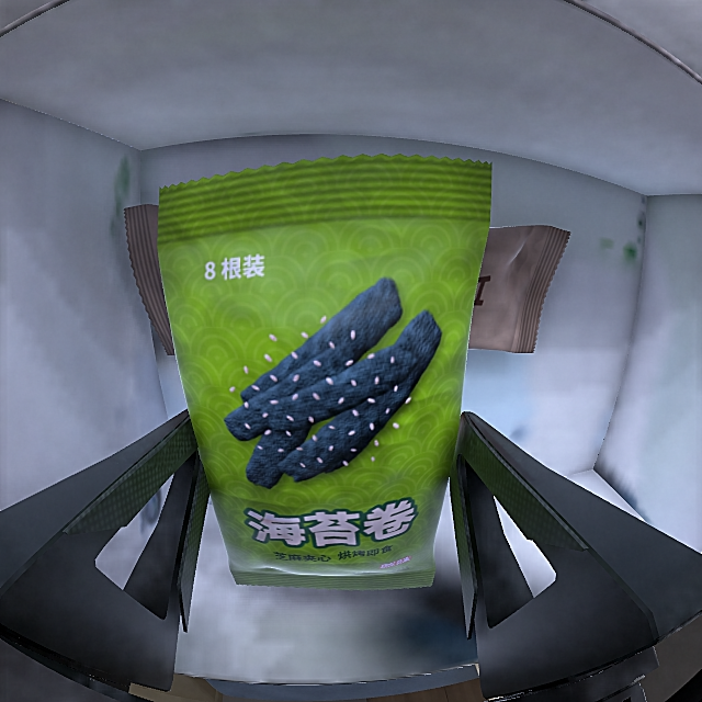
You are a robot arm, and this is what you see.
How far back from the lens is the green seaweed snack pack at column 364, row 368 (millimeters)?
About 73 mm.
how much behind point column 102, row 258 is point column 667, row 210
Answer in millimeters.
by 28 mm
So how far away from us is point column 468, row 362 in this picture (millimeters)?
177 mm from the camera.
